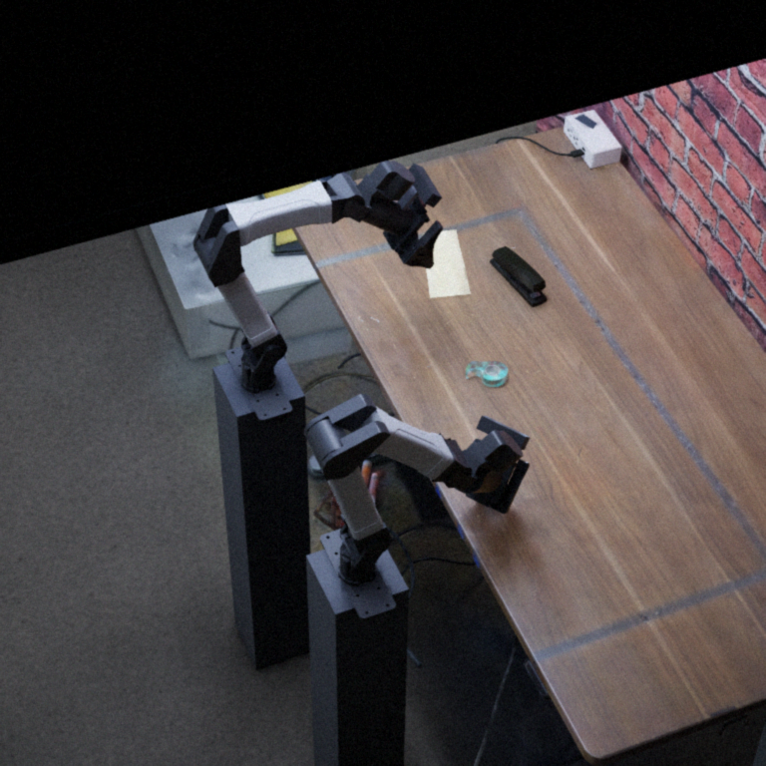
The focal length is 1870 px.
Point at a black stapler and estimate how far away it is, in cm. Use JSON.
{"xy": [529, 282], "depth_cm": 375.4}
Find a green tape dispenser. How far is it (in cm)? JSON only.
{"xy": [499, 370], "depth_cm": 363.5}
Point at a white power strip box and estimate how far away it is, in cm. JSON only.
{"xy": [598, 155], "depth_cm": 404.0}
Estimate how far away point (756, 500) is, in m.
3.442
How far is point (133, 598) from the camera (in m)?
4.346
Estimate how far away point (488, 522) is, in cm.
340.3
